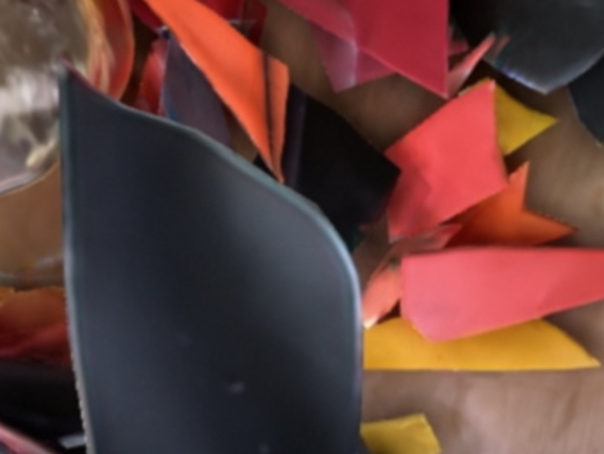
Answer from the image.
- If I drew a straight line from the tapered salmon scrap @ [485, 295] to the point at [44, 77], how long would it be? No need to be exact.
- About 16 centimeters, straight-line.
- If you stretched a string from the point at [374, 165] straight to the long black scrap @ [182, 389], how long would it be? No need to be exact.
- Roughly 16 centimeters in a straight line.
- What's the camera's distance to the point at [44, 77]? No need to be exact.
- Close to 15 centimeters.
